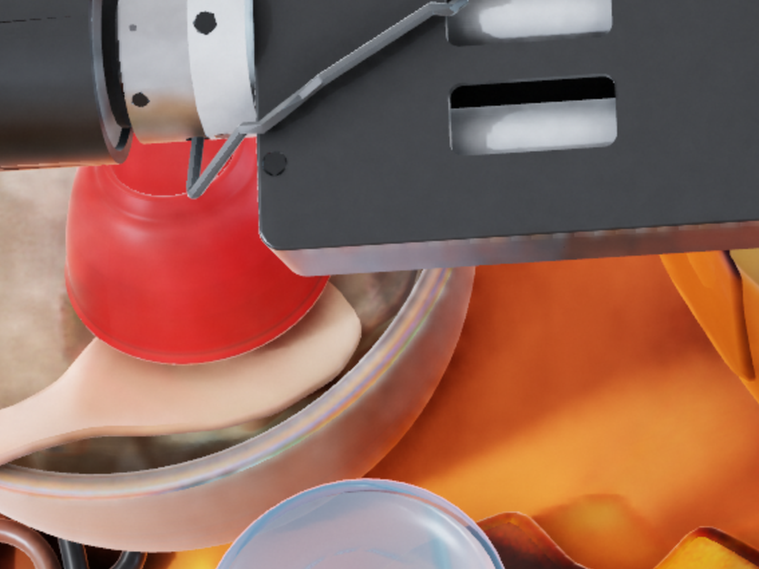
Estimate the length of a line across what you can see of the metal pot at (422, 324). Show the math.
Actual span ≈ 14.8 cm
Opposite edges: (48, 534), (454, 347)
Span in pixels = √((454 - 48)² + (534 - 347)²) = 447 px
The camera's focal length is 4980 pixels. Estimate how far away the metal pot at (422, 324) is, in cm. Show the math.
Depth = focal length · actual span / span in pixels = 4980 · 14.8 / 447 = 164.9 cm
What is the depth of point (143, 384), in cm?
161.2
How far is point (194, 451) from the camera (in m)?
1.629
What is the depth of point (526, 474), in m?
1.706
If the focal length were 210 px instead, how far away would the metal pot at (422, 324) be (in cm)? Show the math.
Depth = focal length · actual span / span in pixels = 210 · 14.8 / 447 = 7.0 cm
